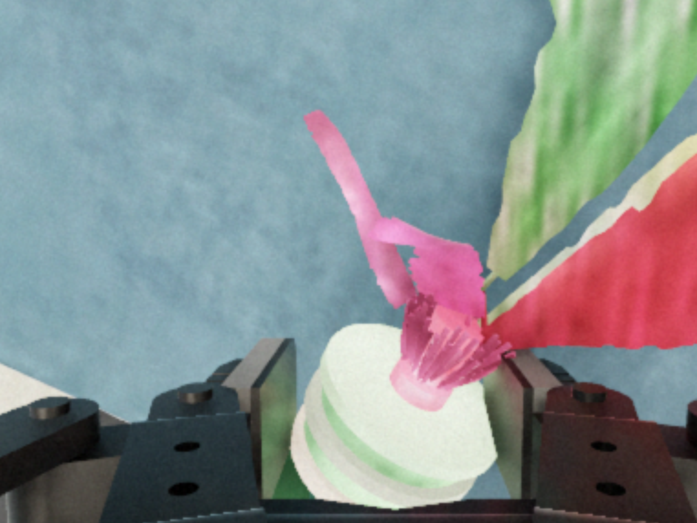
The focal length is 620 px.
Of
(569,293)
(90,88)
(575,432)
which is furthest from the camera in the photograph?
(90,88)

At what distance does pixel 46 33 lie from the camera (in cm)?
21.7

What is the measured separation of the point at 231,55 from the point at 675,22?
0.142 m

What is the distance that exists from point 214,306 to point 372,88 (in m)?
0.097

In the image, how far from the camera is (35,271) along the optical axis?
0.247 m

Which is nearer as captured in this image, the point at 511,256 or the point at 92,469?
the point at 92,469

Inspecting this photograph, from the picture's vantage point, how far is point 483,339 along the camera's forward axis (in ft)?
0.389

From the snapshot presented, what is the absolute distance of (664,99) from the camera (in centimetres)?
9.7

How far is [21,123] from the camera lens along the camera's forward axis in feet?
0.755

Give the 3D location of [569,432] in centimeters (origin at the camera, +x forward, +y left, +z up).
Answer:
(6.4, -2.3, -1.8)

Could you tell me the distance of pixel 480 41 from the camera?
17.8 centimetres

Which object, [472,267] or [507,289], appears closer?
[472,267]

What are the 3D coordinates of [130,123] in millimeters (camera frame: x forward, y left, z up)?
(218, 74, 47)

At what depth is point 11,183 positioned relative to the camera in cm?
23.9

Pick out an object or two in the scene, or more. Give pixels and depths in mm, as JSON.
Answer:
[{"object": "feathered shuttlecock", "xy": [643, 267], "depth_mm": 98}]

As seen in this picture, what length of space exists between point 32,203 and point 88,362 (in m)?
0.065

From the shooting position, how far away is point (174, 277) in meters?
0.230

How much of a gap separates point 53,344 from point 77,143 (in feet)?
0.274
